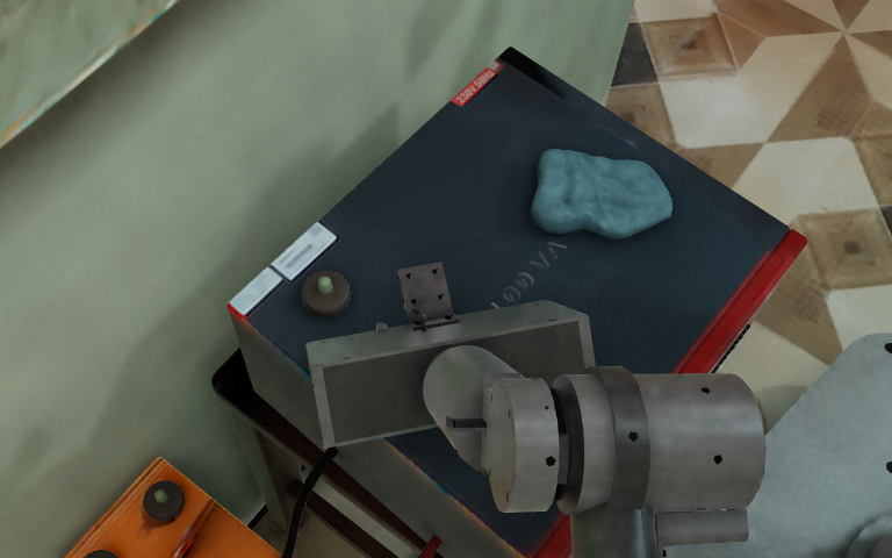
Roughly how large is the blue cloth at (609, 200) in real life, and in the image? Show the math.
True span ≈ 11.0 cm
Opposite edges: (536, 189), (672, 210)
Span in the image = √((672 − 536)² + (210 − 189)²) = 138 px
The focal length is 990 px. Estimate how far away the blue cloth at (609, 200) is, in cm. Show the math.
Depth = focal length × true span / span in the image = 990 × 11.0 / 138 = 78.9 cm
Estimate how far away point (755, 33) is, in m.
1.719
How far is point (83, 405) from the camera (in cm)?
74.6
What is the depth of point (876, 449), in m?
1.033
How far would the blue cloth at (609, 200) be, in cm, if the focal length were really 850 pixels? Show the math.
Depth = focal length × true span / span in the image = 850 × 11.0 / 138 = 67.8 cm
